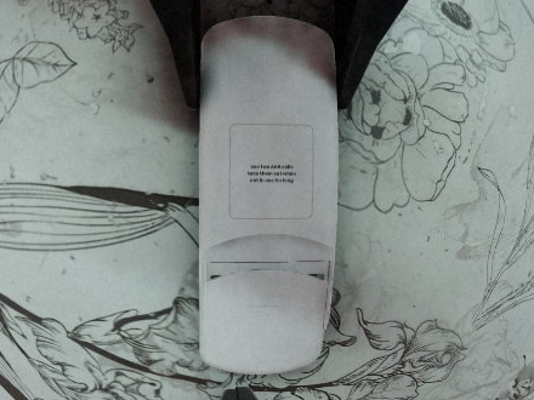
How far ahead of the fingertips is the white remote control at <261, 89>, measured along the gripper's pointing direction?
roughly 2.6 cm

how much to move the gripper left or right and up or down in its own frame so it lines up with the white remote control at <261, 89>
right by 1.0 cm and up by 12.1 cm

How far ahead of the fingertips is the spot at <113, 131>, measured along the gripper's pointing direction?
roughly 4.6 cm

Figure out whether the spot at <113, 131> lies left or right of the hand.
left

